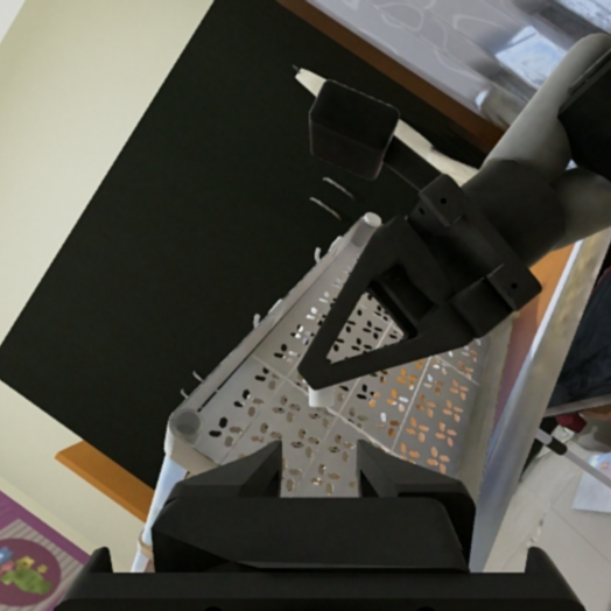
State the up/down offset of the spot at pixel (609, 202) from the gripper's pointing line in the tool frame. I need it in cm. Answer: Up by 10.6cm.
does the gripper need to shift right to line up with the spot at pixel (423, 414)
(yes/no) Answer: Yes.
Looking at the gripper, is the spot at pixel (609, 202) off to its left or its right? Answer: Right.
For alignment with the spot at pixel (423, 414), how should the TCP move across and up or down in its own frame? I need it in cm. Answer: Right by 8.7cm, down by 6.0cm.
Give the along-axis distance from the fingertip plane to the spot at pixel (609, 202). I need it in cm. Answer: Roughly 4.4cm.
